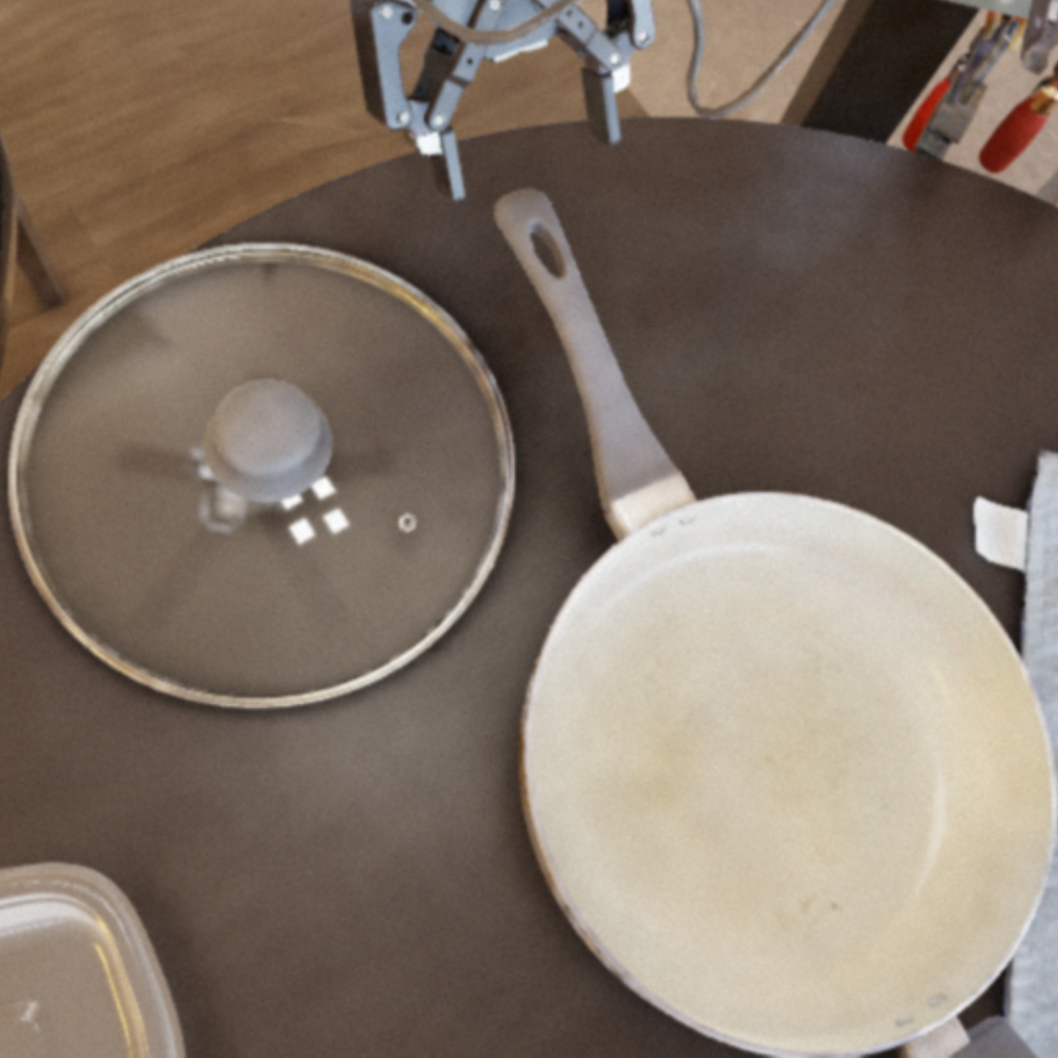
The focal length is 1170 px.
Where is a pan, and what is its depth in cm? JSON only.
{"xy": [830, 859], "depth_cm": 61.4}
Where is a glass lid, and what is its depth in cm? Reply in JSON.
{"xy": [315, 418], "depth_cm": 60.2}
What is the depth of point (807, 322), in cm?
73.5
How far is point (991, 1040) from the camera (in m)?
0.54
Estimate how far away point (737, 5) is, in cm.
179.8
